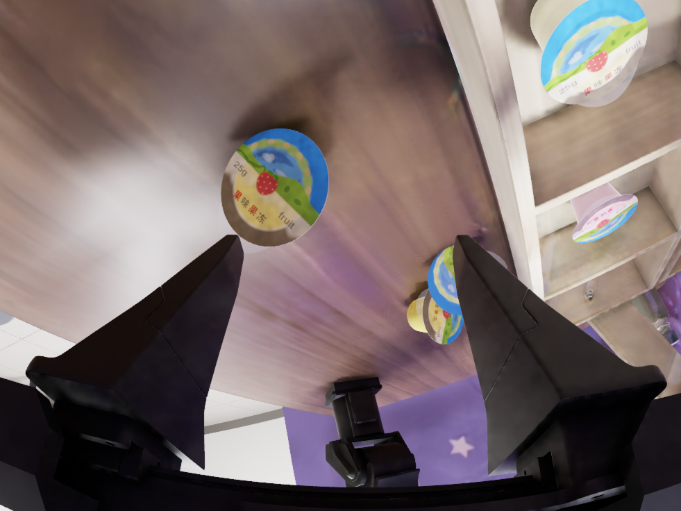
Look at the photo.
### In gripper-forward terms, how far away is the jelly cup at 608,32 from the tips (inches)?
1.5

### Lateral offset direction of the pink jelly cup at 603,206 relative to the TCP: left or right?
right

### the depth at the yellow jelly cup at 266,173 (inches)?
6.8

### Please report the left/right offset of the yellow jelly cup at 266,173 from the gripper. Use inches. Count right as positive.
-1.4

### Check which is nearer my gripper tips — pixel 63,281 or pixel 53,302.
pixel 63,281

### Is the jelly cup at 608,32 located at the right of the gripper, in this picture? (Y/N)
Y

